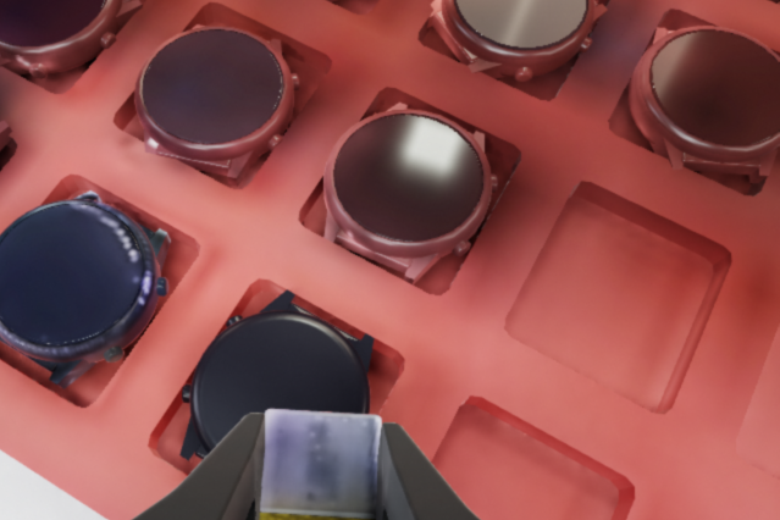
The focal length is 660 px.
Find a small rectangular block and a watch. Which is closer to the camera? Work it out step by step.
Small rectangular block: pixel (299, 476), depth ≈ 11.6 cm
Watch: pixel (405, 195), depth ≈ 19.3 cm
Compare the depths: 11.6 < 19.3
Closer to the camera: small rectangular block
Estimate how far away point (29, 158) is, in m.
0.203
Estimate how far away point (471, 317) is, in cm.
18.7
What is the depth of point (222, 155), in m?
0.200
